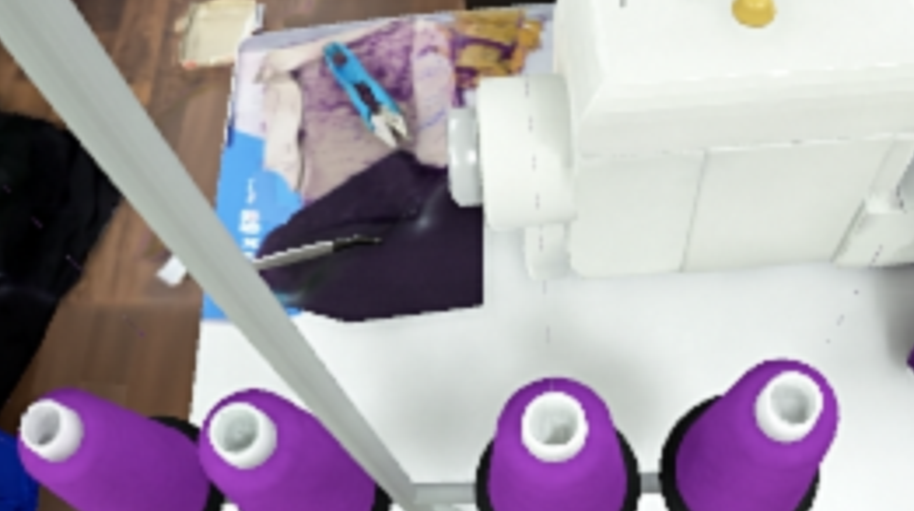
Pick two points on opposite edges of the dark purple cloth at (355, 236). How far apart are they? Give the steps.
True span ≈ 16.0 cm
Endpoints: (280, 236), (482, 236)
Apparent span = 482 − 280 = 202 px
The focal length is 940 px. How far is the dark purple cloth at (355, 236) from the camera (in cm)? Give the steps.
Distance = focal length × true span ÷ apparent span = 940 × 16.0 ÷ 202 = 74.5 cm
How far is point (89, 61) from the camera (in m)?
0.158
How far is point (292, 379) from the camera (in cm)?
28.9
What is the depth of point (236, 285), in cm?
23.2
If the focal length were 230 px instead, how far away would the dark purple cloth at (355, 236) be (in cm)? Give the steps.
Distance = focal length × true span ÷ apparent span = 230 × 16.0 ÷ 202 = 18.2 cm
